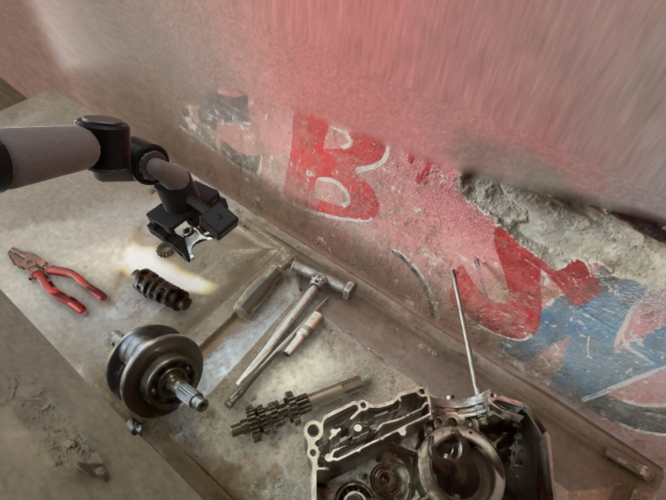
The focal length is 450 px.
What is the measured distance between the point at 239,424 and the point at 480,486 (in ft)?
1.040

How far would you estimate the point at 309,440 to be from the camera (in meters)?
0.523

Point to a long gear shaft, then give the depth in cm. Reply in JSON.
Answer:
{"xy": [252, 422], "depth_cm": 59.4}

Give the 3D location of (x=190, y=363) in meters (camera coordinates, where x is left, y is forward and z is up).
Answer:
(0.196, 0.620, -0.156)

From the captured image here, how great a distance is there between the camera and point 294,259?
2.725 feet

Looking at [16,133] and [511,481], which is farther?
[511,481]

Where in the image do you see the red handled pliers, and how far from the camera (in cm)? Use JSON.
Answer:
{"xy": [42, 277], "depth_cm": 78.1}

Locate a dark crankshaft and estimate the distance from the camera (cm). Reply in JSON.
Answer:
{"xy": [166, 372], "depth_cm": 59.5}

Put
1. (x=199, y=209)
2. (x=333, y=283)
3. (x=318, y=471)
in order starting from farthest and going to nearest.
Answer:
(x=333, y=283), (x=199, y=209), (x=318, y=471)

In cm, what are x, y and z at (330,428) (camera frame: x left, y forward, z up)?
(0.3, 57.7, -22.8)

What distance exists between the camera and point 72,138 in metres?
0.507

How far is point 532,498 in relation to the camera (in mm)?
540

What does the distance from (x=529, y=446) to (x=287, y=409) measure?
0.318 metres

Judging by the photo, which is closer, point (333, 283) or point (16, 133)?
point (16, 133)

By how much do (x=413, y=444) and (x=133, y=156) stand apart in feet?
1.755

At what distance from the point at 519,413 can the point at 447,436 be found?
0.316 ft

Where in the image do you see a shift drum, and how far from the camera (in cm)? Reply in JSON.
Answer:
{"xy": [158, 292], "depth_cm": 73.7}

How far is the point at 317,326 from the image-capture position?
2.375 feet

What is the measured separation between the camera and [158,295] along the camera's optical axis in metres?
0.738

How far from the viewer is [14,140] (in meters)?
0.444

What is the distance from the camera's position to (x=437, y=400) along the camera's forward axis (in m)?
0.594
